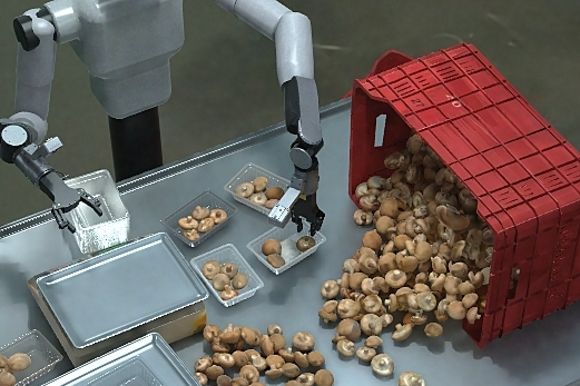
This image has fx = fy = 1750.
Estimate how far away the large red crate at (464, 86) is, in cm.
412.8
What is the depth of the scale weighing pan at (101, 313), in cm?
413.6
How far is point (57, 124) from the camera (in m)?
5.674
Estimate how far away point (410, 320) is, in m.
4.103
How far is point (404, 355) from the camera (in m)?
4.073
